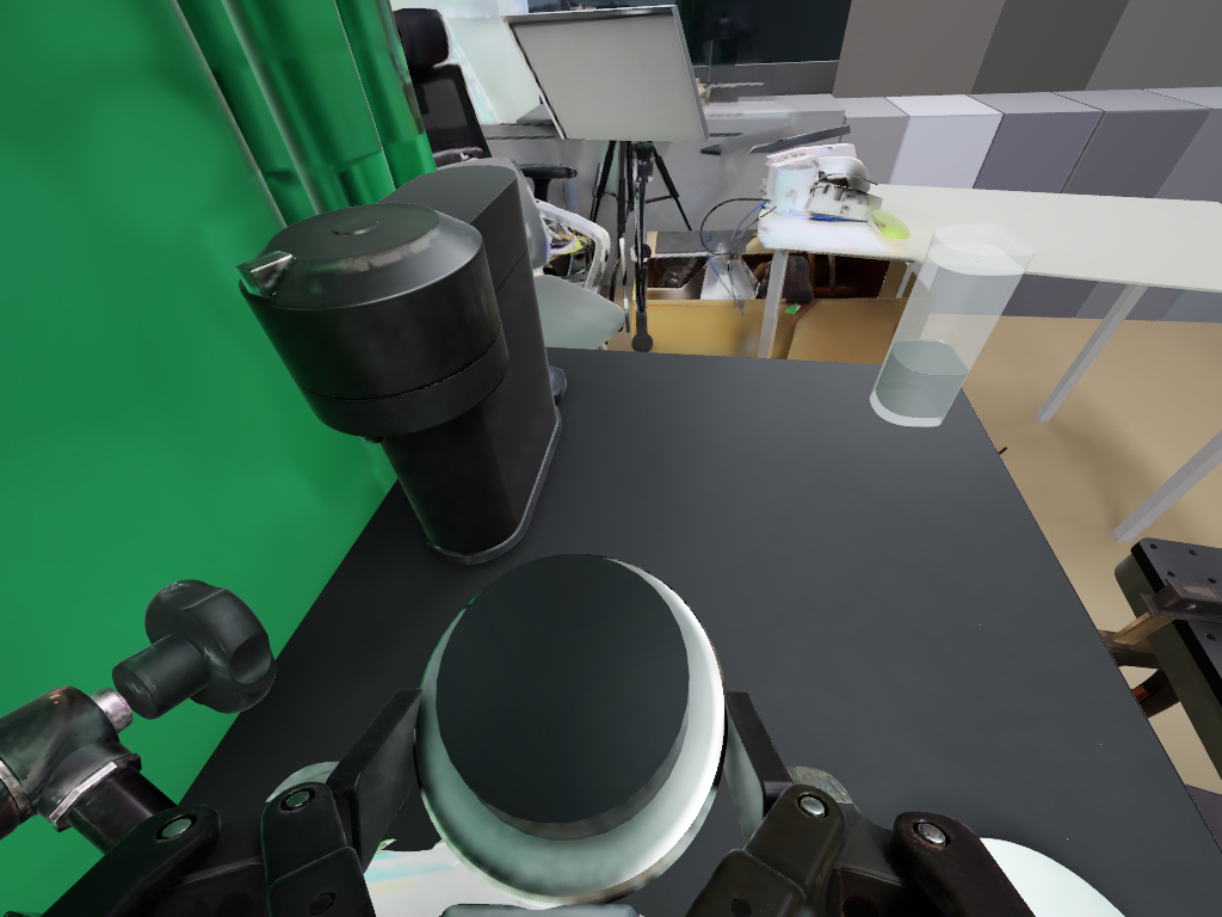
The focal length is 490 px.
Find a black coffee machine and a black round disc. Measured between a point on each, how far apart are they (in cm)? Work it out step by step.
Black coffee machine: at (434, 359), depth: about 30.3 cm
Black round disc: at (516, 770), depth: about 10.4 cm
Gap in the image plane: about 15.6 cm
Depth gap = 30.3 - 10.4 = 19.9 cm
Distance = sqrt(gap in the image plane^2 + depth gap^2) = sqrt(15.6^2 + 19.9^2) = 25.3 cm
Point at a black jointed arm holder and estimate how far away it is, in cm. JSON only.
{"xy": [103, 802], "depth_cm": 17.5}
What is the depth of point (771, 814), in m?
0.089
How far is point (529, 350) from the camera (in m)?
0.494
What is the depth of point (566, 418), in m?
0.648
